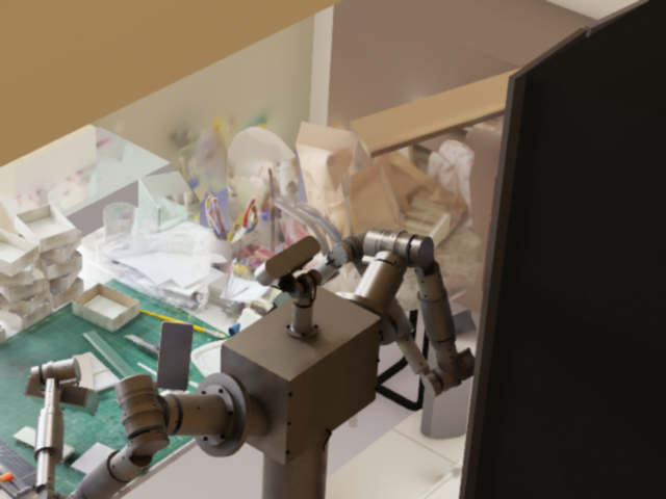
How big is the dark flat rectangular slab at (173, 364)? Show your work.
Actual size ≈ 16.1 cm
Opposite edges: (171, 389), (178, 322)
Size in pixels = √((178 − 171)² + (389 − 322)²) = 67 px
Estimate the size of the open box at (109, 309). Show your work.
Actual size ≈ 14.8 cm
Opposite edges: (79, 295), (131, 319)
Size in pixels = √((131 − 79)² + (319 − 295)²) = 57 px
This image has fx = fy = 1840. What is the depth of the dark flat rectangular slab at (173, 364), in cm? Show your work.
Depth = focal length × actual size / size in pixels = 1840 × 16.1 / 67 = 442.1 cm
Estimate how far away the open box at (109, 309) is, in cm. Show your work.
Depth = focal length × actual size / size in pixels = 1840 × 14.8 / 57 = 477.8 cm
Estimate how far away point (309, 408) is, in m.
3.69
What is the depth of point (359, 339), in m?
3.74
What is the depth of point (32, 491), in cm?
407.8
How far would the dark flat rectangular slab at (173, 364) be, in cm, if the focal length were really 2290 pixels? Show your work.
Depth = focal length × actual size / size in pixels = 2290 × 16.1 / 67 = 550.3 cm
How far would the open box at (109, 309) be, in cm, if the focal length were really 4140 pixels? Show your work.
Depth = focal length × actual size / size in pixels = 4140 × 14.8 / 57 = 1074.9 cm
